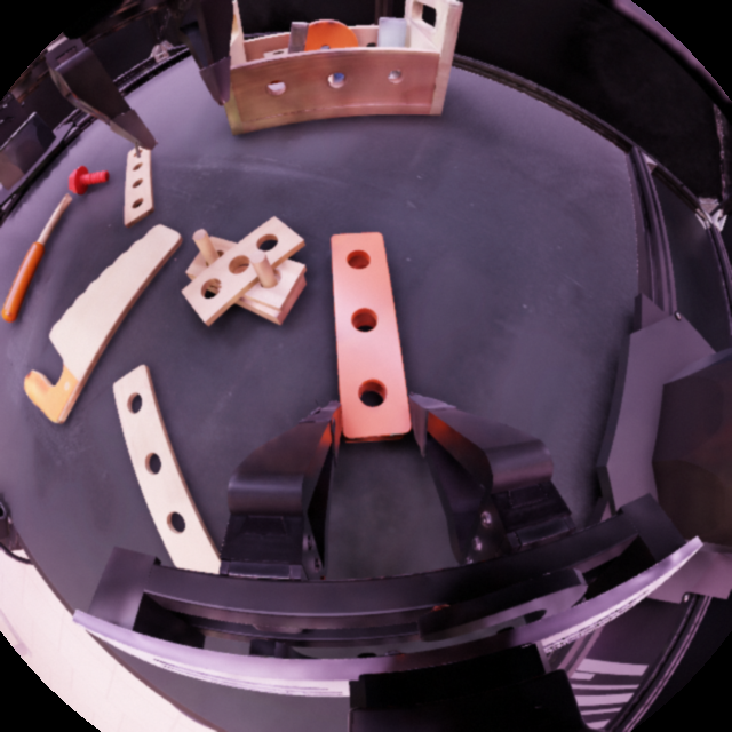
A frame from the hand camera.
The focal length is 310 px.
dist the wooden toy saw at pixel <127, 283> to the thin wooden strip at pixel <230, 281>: 9.5 cm
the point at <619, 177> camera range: 23.4 cm
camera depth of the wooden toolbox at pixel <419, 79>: 19.4 cm
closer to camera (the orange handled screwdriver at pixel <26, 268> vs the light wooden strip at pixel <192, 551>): The light wooden strip
